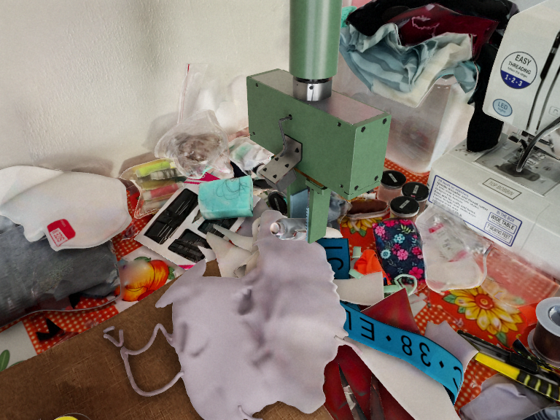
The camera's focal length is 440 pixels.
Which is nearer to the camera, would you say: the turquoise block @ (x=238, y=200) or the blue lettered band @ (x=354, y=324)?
The blue lettered band.

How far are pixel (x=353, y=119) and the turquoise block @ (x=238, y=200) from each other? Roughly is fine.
~33 cm.

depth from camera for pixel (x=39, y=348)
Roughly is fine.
~54 cm.

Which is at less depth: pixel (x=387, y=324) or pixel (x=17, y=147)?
Pixel (x=387, y=324).

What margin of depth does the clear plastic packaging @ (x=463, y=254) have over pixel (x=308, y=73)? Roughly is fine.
~24 cm.

